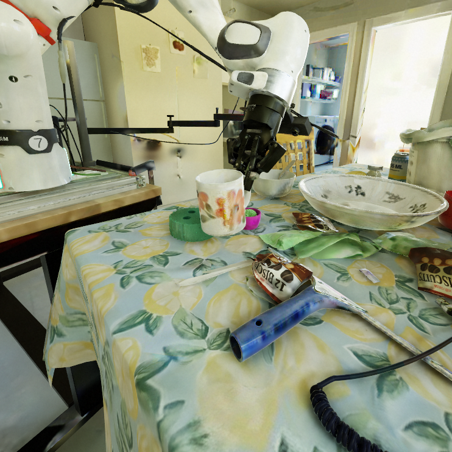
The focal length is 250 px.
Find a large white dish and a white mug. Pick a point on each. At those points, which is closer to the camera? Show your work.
Large white dish: at (401, 204), depth ~ 66.8 cm
White mug: at (212, 187), depth ~ 40.0 cm
Compare the depths: 40.0 < 66.8
Answer: white mug
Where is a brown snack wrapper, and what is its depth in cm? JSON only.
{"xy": [283, 277], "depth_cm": 34.5}
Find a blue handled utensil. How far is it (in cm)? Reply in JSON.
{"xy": [318, 300], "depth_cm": 30.2}
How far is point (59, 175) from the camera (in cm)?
63.8
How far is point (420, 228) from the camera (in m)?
0.584
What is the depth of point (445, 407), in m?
0.220
